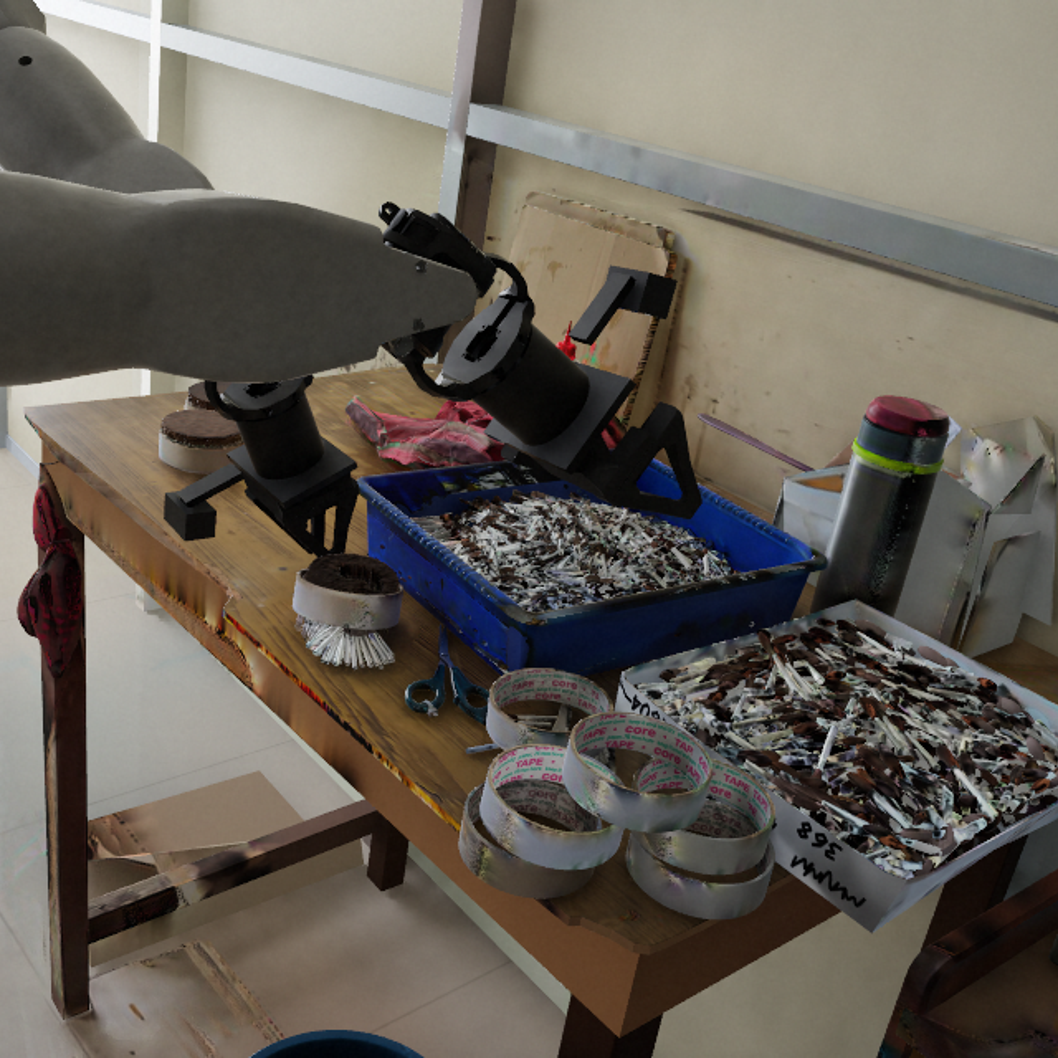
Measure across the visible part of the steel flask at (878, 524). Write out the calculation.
Actual span: about 16.7 cm
Endpoints: (859, 600), (912, 398)
Span in the image = sqrt((912 - 859)^2 + (600 - 398)^2) = 209 px
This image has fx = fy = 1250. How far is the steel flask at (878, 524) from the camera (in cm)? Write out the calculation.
Distance = focal length * actual span / span in the image = 1250 * 16.7 / 209 = 99.9 cm
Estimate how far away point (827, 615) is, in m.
0.999
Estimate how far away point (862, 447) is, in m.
0.994
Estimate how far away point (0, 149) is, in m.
0.956
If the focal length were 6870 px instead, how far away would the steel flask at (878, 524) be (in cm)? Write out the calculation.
Distance = focal length * actual span / span in the image = 6870 * 16.7 / 209 = 548.9 cm
